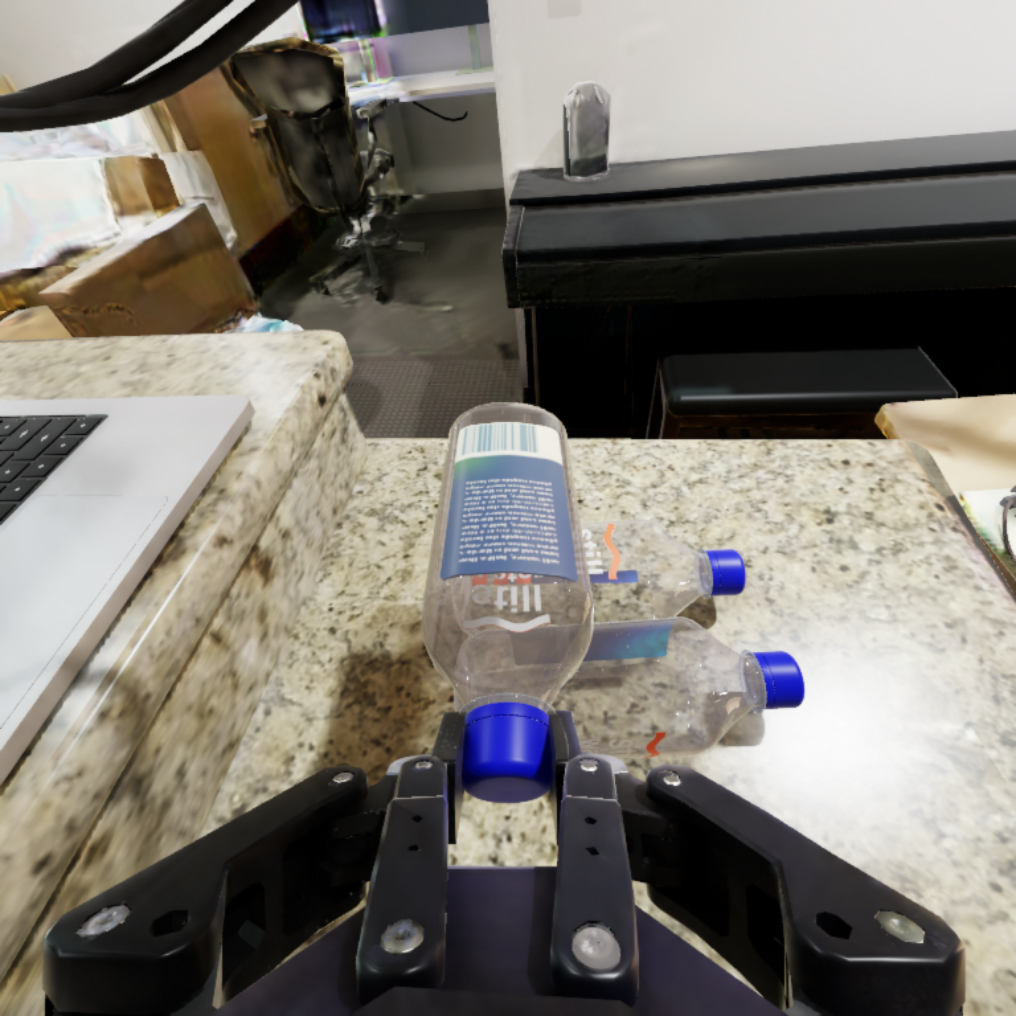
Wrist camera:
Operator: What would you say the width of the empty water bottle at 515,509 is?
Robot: I'd estimate 0.059 m.
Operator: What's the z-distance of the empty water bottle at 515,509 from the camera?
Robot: About 0.192 m.
